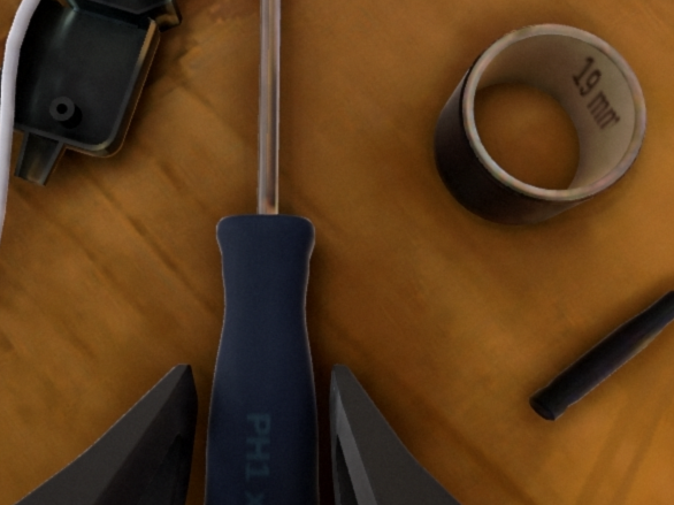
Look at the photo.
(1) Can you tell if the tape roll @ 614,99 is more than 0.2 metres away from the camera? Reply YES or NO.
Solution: NO
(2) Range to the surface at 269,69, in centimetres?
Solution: 10.4 centimetres
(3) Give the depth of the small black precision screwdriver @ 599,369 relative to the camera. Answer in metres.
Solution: 0.103 metres
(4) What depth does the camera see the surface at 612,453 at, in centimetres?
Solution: 10.6 centimetres
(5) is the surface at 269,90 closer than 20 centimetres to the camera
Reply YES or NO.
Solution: YES
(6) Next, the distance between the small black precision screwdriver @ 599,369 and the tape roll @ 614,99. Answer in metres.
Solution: 0.064 metres
